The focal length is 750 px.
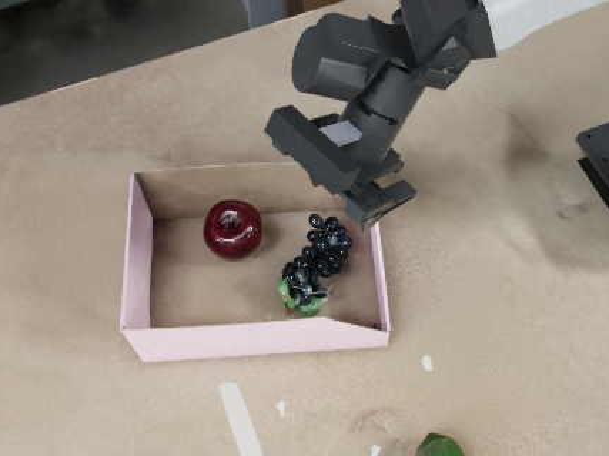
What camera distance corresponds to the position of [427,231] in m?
1.01

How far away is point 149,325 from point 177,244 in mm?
121

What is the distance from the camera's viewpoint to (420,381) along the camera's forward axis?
2.998ft

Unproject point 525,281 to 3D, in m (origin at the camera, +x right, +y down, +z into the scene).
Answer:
(0.291, 0.070, 0.976)

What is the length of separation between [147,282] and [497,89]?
59.5 cm

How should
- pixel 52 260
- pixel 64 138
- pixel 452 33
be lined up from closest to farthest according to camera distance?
pixel 452 33 → pixel 52 260 → pixel 64 138

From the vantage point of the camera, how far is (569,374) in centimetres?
91.4

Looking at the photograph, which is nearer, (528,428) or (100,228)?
(528,428)

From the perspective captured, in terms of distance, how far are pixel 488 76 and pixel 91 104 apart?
0.61 meters

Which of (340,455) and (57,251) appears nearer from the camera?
(340,455)

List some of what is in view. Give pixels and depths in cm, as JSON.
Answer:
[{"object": "dark grapes", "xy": [305, 268], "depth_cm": 93.6}, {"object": "dark red apple", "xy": [241, 237], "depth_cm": 92.8}]

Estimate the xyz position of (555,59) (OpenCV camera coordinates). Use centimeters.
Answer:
(39.2, -26.4, 115.9)

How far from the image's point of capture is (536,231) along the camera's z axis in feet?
3.32

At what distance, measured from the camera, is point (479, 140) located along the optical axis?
108.7cm

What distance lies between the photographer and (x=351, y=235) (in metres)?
1.01

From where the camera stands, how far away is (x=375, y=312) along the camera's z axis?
954mm

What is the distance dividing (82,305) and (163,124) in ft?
0.99

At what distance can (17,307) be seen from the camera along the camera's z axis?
3.195 ft
